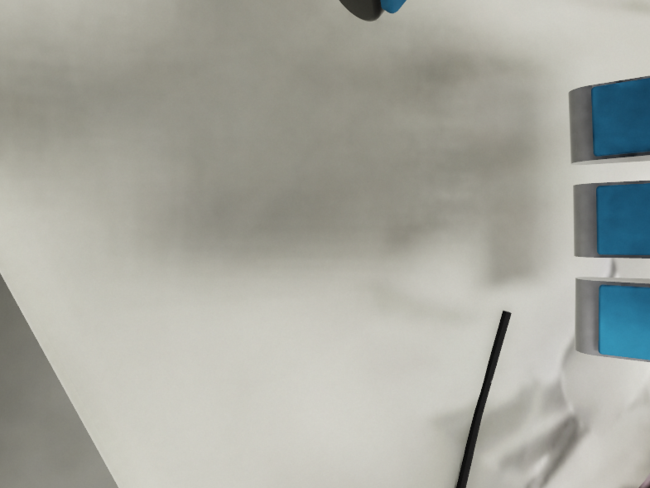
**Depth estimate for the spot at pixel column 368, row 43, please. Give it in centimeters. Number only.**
17.9

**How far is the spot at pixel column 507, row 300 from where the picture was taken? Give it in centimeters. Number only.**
20.9

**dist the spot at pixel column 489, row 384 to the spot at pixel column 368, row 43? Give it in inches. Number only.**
6.6

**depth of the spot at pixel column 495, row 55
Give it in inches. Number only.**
7.7

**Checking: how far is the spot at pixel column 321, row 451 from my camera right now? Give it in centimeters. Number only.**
18.9

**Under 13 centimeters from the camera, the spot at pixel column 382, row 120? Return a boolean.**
False

